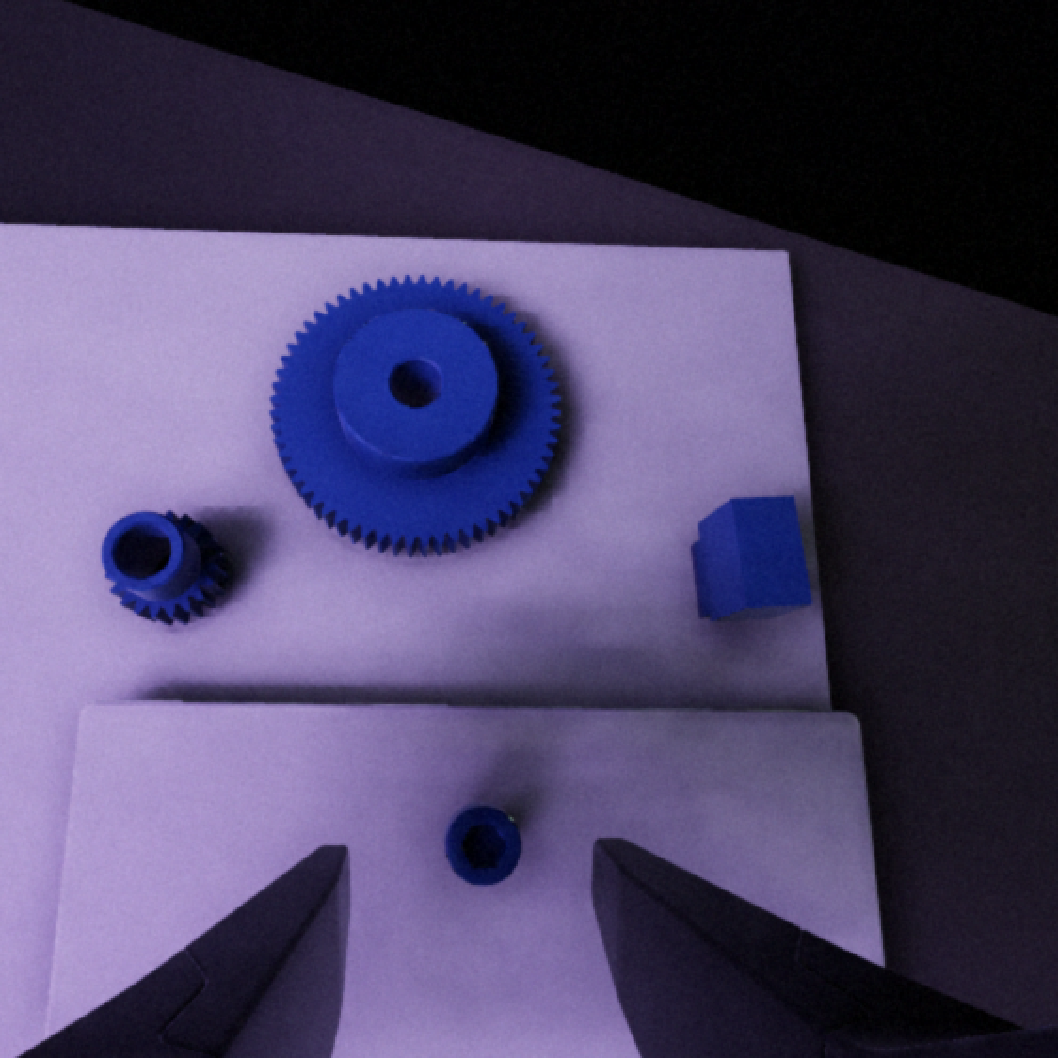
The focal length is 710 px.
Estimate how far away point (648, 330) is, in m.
0.168
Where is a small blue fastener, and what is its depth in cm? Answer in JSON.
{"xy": [490, 846], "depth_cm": 12.2}
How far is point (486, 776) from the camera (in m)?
0.134
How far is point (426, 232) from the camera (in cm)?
17.9
